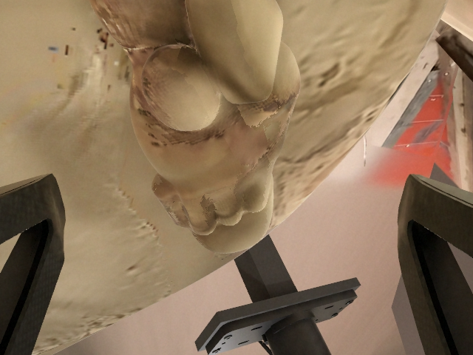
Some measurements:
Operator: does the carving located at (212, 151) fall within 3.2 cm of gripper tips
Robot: No.
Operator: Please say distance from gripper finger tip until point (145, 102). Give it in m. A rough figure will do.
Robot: 0.05 m.
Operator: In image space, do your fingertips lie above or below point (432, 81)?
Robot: Below.
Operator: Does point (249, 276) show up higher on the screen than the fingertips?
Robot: No.
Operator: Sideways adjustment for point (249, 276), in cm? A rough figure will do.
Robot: Right by 2 cm.
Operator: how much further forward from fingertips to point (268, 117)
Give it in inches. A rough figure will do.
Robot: 2 in.
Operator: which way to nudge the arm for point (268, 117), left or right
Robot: Right.
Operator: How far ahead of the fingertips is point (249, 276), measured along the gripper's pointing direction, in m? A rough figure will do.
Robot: 0.30 m.
